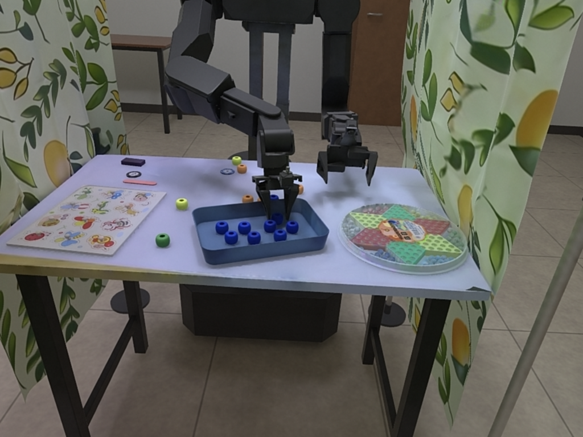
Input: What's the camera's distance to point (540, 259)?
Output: 231.1 centimetres.
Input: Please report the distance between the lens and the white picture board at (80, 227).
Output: 90.3 centimetres.
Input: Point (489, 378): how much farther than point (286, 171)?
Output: 70.8 centimetres.
